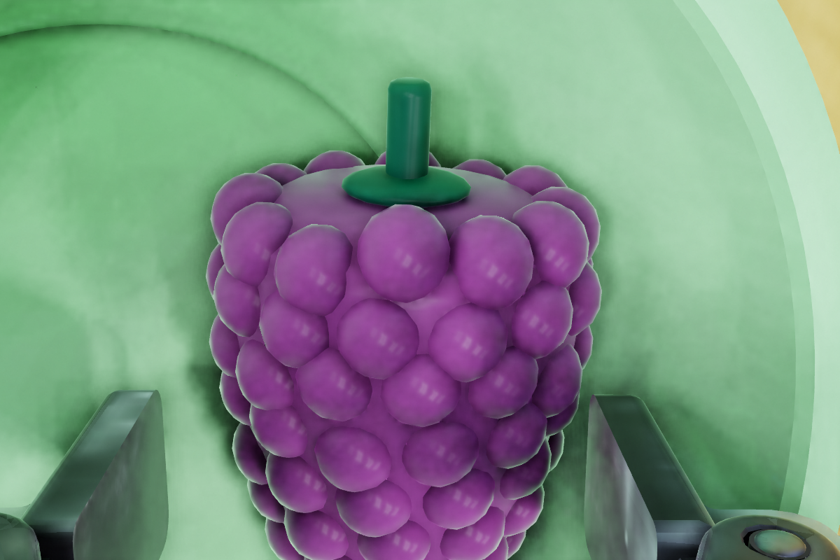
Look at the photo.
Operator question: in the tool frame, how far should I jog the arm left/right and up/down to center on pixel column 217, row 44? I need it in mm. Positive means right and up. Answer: -21, 52
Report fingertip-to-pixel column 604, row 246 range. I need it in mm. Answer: 41
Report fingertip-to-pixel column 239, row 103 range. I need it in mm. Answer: 49
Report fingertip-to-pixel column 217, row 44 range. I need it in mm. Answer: 57
